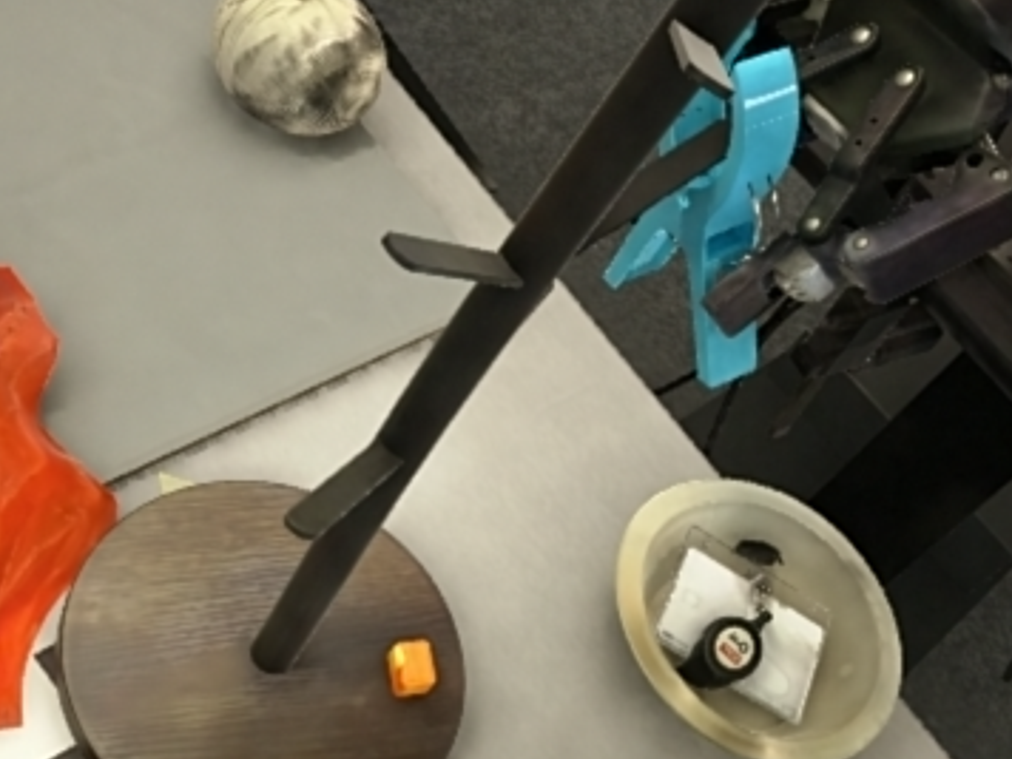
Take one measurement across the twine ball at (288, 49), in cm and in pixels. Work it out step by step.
True span ≈ 8.9 cm
Endpoints: (213, 24), (383, 81)
Span in pixels = √((383 − 213)² + (81 − 24)²) = 179 px
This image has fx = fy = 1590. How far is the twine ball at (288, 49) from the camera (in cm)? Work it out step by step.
Depth = focal length × true span ÷ span in pixels = 1590 × 8.9 ÷ 179 = 79.1 cm
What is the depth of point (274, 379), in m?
0.753
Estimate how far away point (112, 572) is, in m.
0.651
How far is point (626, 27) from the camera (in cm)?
232.2
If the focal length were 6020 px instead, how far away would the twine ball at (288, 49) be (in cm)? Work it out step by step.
Depth = focal length × true span ÷ span in pixels = 6020 × 8.9 ÷ 179 = 299.3 cm
